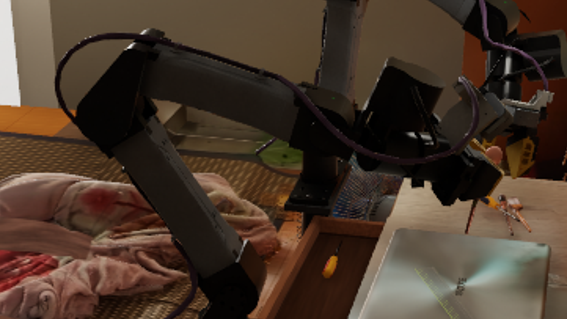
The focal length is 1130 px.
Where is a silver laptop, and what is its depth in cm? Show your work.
Pixel: (501, 271)
Edges: (370, 289), (544, 308)
Span in pixels = √((544 - 370)² + (308 - 289)²) = 175 px
Real span ≈ 24.3 cm
Depth = focal length × real span / span in pixels = 1130 × 24.3 / 175 = 156.9 cm
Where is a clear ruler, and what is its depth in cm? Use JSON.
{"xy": [445, 291], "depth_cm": 160.0}
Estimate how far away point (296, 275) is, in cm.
179.9
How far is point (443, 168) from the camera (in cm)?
132.2
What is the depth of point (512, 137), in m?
1.76
